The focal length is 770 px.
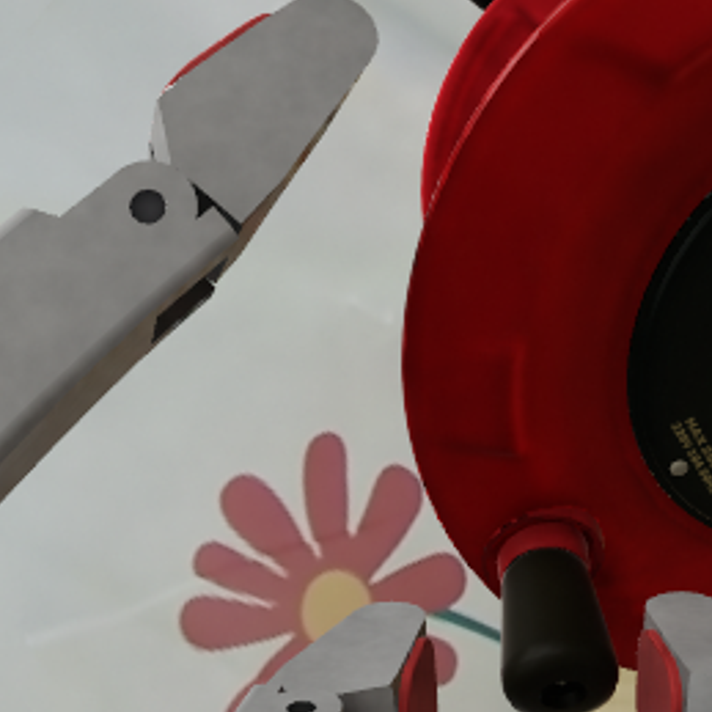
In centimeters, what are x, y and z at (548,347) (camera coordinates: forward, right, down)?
(16.7, 4.3, -0.2)

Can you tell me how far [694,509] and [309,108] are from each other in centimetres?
14.8

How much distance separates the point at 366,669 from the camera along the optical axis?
0.511ft

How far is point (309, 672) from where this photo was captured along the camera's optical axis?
0.156 m

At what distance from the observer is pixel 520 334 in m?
0.164

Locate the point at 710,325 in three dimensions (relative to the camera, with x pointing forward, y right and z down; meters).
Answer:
(0.166, 0.083, -0.008)

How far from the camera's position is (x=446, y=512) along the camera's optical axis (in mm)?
188

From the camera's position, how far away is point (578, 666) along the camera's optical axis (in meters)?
0.150

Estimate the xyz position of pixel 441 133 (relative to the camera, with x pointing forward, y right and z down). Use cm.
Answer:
(28.0, 3.0, -8.4)

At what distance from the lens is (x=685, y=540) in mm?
199

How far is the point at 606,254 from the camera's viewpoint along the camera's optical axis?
158mm

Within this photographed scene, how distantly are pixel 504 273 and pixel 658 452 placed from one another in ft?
0.225

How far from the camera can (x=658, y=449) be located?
0.604 ft

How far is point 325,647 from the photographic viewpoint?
168mm
